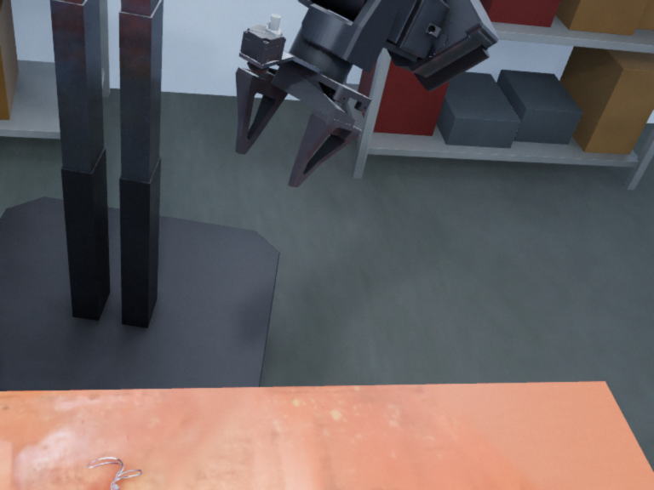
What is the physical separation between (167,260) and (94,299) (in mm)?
227

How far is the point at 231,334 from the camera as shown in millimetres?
1455

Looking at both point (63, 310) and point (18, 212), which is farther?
point (18, 212)

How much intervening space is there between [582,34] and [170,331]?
1539mm

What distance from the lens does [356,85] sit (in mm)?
2613

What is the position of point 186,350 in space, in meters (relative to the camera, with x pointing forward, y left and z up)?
(1.408, 0.266, -0.200)

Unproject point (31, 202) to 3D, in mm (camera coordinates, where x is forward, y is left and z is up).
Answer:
(1648, 659, 96)

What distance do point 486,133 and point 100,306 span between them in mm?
1451

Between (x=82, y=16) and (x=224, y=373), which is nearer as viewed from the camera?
(x=82, y=16)

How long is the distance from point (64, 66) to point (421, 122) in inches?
58.70

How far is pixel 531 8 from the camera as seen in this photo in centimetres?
215.1

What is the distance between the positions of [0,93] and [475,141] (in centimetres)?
144.0

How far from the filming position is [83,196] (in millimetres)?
1231

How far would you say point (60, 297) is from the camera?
4.770 ft

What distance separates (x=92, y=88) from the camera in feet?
3.705

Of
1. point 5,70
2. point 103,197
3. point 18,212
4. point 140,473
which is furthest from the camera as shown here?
point 5,70

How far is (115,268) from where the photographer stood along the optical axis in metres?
1.538

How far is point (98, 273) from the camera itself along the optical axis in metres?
1.357

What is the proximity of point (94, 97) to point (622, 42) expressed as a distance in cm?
168.2

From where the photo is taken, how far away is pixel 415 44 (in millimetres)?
762

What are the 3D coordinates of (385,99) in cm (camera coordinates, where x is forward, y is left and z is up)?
(231.6, -18.3, 45.4)

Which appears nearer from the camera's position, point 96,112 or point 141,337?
point 96,112

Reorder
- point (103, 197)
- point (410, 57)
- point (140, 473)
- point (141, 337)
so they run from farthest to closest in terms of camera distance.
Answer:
point (141, 337), point (103, 197), point (410, 57), point (140, 473)
